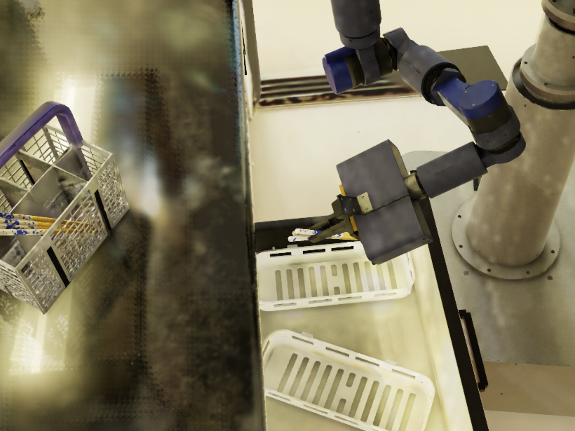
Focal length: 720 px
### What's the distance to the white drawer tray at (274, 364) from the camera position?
around 1.17 m

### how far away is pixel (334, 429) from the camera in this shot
around 1.10 m

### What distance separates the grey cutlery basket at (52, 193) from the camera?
around 1.03 m

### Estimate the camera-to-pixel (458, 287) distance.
around 1.62 m

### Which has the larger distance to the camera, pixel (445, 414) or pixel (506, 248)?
pixel (506, 248)

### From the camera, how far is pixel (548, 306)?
around 1.58 m

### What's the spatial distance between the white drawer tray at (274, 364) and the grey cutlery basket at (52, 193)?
around 0.43 m

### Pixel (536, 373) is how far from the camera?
around 1.53 m

